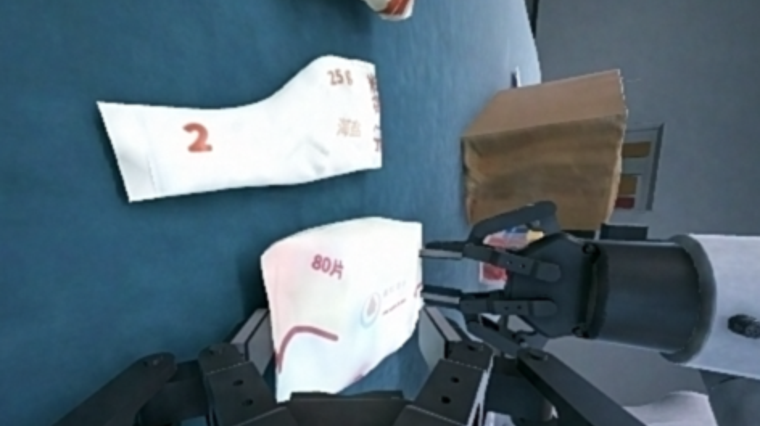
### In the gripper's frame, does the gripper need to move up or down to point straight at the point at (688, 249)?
up

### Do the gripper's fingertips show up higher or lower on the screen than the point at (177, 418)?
higher

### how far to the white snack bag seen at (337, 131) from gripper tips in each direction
left 0.5cm, then up 9.8cm, then forward 2.7cm

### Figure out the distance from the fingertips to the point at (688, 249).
approximately 22.6cm

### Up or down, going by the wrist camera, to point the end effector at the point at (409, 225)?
up

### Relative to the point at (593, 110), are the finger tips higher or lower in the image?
lower

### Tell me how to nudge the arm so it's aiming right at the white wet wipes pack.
left 0.2cm, then down 0.6cm

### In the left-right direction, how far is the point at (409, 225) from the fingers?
right 4.8cm

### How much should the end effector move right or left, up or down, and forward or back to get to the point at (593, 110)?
right 25.8cm, then up 15.2cm, then forward 19.1cm

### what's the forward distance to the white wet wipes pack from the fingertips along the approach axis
approximately 1.2cm

